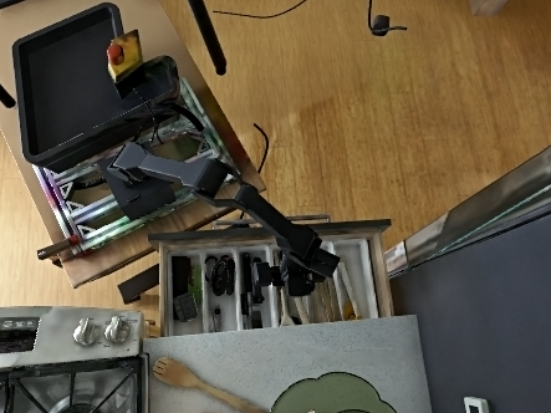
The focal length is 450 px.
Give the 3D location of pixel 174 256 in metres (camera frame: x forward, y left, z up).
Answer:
(1.255, 0.282, -0.142)

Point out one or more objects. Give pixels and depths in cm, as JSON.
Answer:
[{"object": "drawer", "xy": [173, 243], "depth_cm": 119.9}, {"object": "cutlery tray", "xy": [203, 326], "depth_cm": 120.1}]

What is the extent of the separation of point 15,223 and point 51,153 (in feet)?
3.51

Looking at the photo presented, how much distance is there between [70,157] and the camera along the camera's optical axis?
3.998 feet

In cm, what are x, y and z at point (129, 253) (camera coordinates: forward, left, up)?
(127.4, 41.3, -13.3)

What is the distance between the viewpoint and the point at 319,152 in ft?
7.32

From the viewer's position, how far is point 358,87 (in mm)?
2366

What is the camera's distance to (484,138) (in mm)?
2333

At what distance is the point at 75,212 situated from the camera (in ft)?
4.13

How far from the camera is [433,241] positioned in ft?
3.44

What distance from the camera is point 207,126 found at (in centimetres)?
138.2

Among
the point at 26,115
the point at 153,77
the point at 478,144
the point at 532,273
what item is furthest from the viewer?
the point at 478,144

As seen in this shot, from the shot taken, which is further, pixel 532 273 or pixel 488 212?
pixel 488 212

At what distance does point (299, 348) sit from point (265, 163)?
1252 mm

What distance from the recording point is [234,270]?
124.0cm

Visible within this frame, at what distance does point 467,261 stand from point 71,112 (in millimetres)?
1047

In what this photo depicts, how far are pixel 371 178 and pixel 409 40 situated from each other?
0.88m

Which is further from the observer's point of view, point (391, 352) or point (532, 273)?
point (391, 352)
